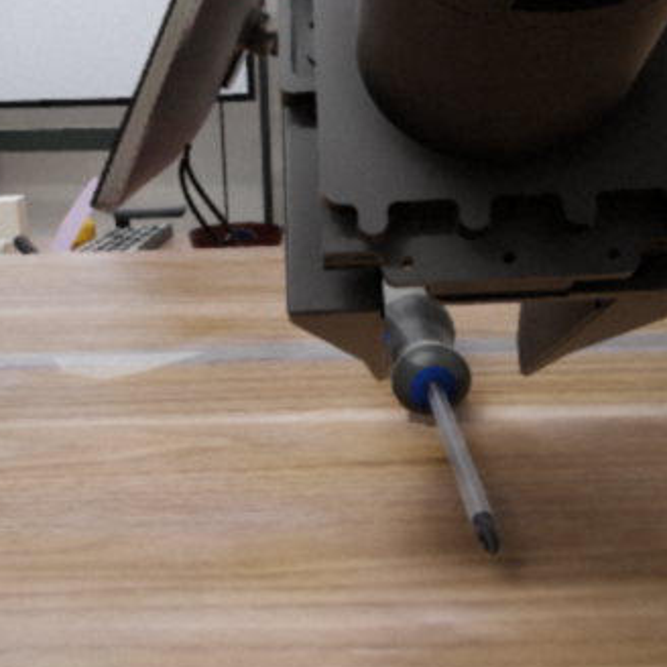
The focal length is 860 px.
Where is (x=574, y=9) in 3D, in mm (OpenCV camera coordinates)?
(34, -47, 128)

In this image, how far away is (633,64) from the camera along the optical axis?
0.153 metres

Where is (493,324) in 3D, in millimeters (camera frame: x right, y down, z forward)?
(79, -5, 440)

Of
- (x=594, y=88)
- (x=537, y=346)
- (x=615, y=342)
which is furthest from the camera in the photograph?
(x=615, y=342)

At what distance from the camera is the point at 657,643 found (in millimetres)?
197

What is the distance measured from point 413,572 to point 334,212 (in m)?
0.100

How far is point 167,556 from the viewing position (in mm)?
232

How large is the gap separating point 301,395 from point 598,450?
114 millimetres

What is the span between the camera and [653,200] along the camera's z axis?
0.178m

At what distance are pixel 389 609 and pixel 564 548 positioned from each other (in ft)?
0.182

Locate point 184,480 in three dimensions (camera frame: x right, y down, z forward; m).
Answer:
(-0.048, 0.048, 0.275)

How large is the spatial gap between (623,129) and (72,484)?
7.60 inches

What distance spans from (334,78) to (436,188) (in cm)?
3.2

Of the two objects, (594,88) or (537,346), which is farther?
(537,346)

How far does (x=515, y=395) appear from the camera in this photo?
1.131 feet

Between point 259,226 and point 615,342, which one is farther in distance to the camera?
point 259,226

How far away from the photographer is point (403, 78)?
159 mm

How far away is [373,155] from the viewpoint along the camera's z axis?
0.176m

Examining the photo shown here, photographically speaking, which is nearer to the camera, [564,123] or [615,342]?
[564,123]

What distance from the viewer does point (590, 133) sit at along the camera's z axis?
175mm

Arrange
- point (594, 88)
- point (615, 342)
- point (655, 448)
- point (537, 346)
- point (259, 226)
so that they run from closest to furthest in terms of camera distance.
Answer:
point (594, 88)
point (537, 346)
point (655, 448)
point (615, 342)
point (259, 226)

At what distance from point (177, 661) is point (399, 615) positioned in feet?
0.175

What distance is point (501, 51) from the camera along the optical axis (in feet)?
0.453
